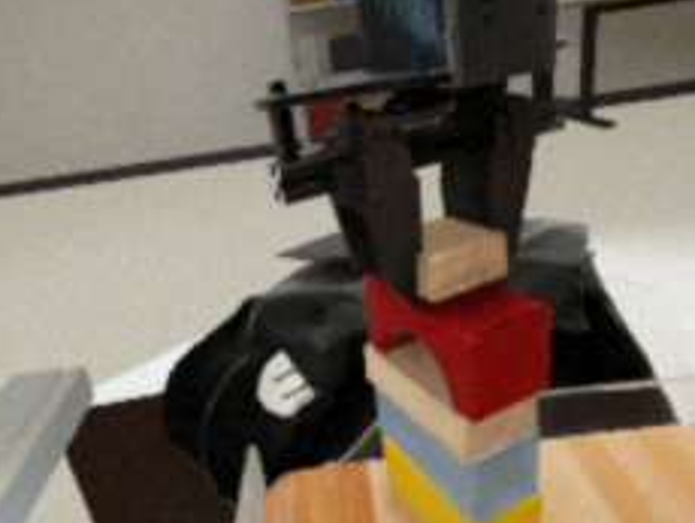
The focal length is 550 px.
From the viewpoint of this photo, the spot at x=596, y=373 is 435 millimetres away.
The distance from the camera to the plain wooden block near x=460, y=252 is 166 millimetres.
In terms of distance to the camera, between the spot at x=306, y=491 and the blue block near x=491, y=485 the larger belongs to the spot at x=306, y=491.
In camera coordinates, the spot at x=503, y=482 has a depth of 181 millimetres.
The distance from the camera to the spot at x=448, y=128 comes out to 166 millimetres.
